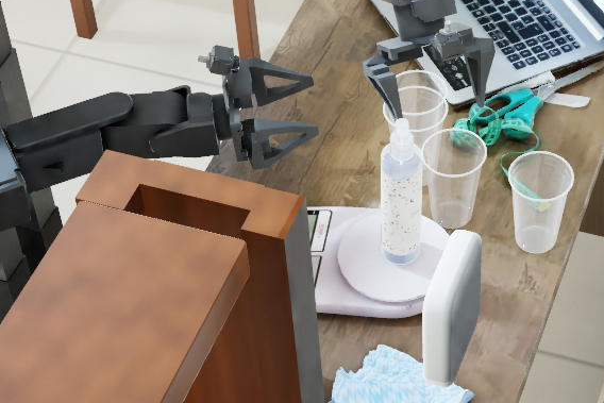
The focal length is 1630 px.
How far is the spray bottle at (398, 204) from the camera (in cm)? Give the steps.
True size: about 4.6 cm
Edges: (380, 204), (420, 204)
Size in the image = 420 - 380 = 40 px
Depth = focal length * true size / size in the image = 1630 * 4.6 / 40 = 187.4 cm
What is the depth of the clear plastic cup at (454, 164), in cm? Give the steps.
True size: about 12.5 cm
Edges: (454, 128), (454, 228)
Size in the image = 228 - 128 = 100 px
Depth = focal length * true size / size in the image = 1630 * 12.5 / 100 = 203.8 cm
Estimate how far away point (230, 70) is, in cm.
189.5
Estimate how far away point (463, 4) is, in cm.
228.2
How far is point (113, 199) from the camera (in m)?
0.820
